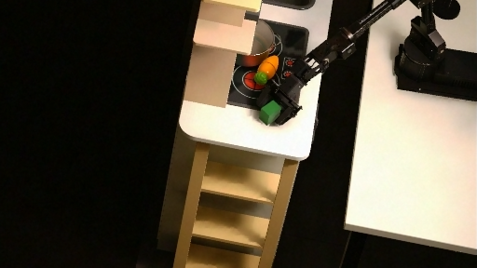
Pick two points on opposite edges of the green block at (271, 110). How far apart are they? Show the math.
Physical size ~ 5.3 cm
Edges: (261, 120), (278, 104)
Apparent size = sqrt((278 - 261)**2 + (120 - 104)**2) = 23 px
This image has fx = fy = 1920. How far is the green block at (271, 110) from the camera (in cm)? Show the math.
Depth = focal length * physical size / apparent size = 1920 * 5.3 / 23 = 442.4 cm
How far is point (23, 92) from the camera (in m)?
4.90
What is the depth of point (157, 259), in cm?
462.8
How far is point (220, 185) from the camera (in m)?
4.33
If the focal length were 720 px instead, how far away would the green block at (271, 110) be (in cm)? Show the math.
Depth = focal length * physical size / apparent size = 720 * 5.3 / 23 = 165.9 cm
